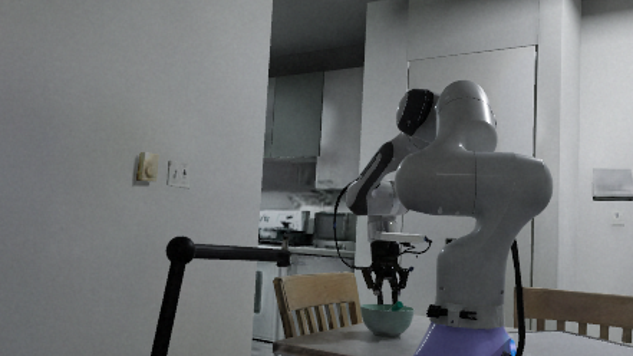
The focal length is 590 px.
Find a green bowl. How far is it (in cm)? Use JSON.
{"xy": [381, 320], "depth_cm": 155.8}
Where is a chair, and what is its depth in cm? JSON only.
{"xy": [333, 284], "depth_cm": 193.3}
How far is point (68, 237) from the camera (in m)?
1.898
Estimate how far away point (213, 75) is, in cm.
246.1
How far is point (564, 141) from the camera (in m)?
3.108
